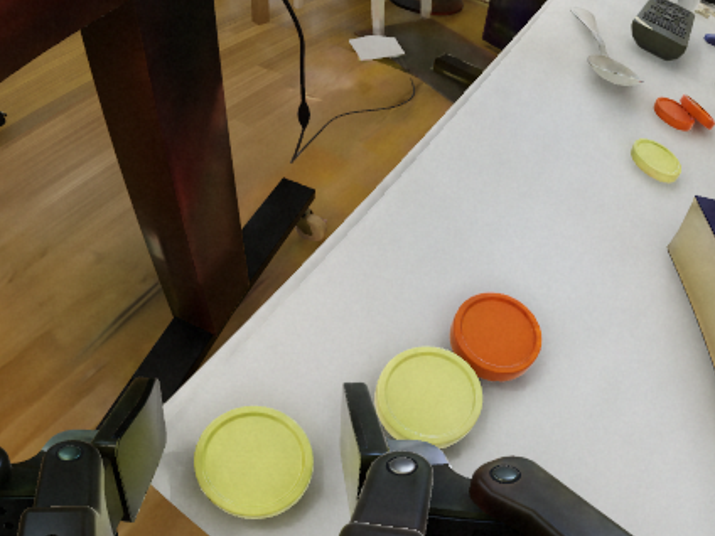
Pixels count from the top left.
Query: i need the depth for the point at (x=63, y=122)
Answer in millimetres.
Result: Approximately 1183 mm.
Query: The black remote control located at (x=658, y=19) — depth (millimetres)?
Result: Approximately 358 mm.
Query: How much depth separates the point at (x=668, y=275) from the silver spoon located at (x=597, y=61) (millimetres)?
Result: Approximately 123 mm.
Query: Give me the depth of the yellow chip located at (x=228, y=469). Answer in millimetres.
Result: Approximately 124 mm.
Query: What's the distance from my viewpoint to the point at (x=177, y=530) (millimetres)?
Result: Approximately 622 mm.
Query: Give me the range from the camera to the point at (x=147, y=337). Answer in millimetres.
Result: Approximately 815 mm.
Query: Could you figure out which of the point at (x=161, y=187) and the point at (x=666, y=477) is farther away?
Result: The point at (x=161, y=187).
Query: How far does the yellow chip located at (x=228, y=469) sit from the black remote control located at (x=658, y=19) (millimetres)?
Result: Approximately 490 mm.
